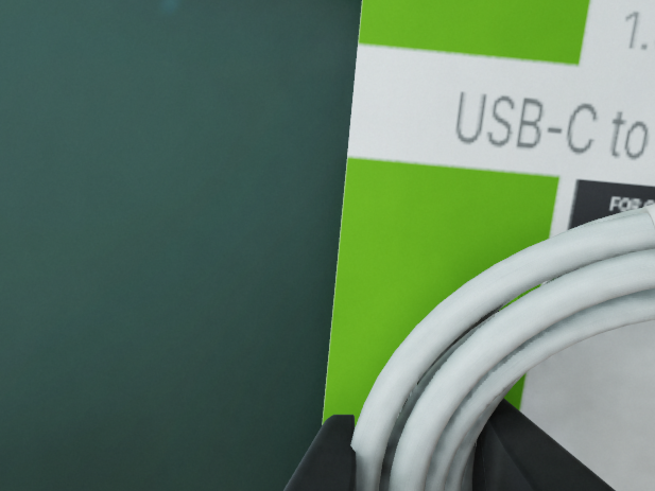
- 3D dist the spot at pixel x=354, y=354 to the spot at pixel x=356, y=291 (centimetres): 1
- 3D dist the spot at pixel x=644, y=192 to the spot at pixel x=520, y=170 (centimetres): 2
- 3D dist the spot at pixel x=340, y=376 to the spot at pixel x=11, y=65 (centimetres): 7
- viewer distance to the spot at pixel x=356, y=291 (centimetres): 13
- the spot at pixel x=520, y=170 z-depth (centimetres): 12
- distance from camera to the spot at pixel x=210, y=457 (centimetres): 14
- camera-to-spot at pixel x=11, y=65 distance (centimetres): 12
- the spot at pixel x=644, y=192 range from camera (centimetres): 12
